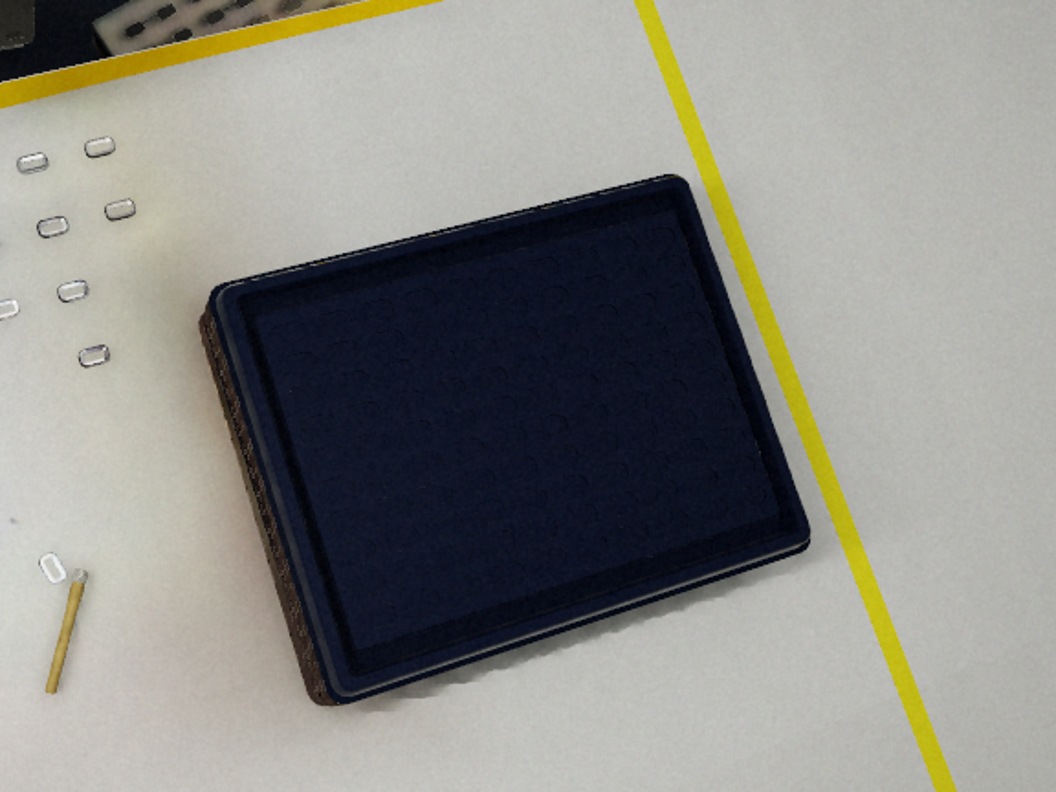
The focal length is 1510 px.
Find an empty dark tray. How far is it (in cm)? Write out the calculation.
Location: (473, 481)
Endpoints: (267, 499), (744, 340)
Apparent span = √((744 − 267)² + (499 − 340)²) = 503 px
Physical span ≈ 25.6 cm
Distance = focal length × physical span / apparent span = 1510 × 25.6 / 503 = 76.9 cm
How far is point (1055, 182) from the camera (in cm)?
90.9
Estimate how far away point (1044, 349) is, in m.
0.882
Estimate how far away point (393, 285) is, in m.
0.730
